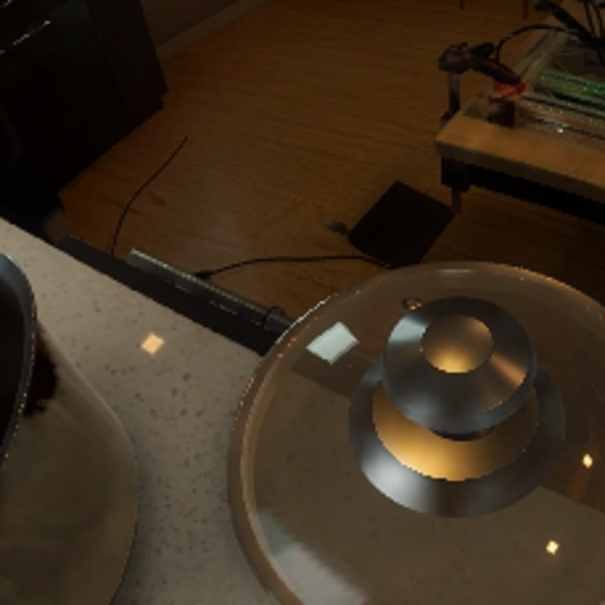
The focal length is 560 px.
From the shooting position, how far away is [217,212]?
75.02 inches

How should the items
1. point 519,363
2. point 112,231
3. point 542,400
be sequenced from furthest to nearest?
point 112,231 → point 542,400 → point 519,363

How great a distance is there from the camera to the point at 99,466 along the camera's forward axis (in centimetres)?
20.5

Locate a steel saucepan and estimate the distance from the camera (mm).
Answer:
(25, 574), 157 mm

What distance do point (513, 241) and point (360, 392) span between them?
4.892ft

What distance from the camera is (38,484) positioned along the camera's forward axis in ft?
0.538

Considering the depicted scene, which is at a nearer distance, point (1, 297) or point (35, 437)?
point (35, 437)

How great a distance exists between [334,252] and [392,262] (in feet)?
0.612

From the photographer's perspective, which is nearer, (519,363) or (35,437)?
(519,363)

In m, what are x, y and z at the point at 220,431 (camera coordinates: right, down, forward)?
(-0.040, 0.060, 0.258)

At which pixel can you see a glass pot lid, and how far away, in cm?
[495,450], 15.7 cm

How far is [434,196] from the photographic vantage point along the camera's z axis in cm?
173.5

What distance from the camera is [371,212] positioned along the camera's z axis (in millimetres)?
1725

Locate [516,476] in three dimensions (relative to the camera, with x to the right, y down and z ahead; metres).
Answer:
(0.063, 0.052, 0.152)

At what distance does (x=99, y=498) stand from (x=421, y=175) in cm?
176.1

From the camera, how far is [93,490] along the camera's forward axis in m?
0.196

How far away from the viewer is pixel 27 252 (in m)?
0.396

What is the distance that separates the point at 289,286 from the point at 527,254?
0.685 m

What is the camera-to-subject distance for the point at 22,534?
0.155 meters
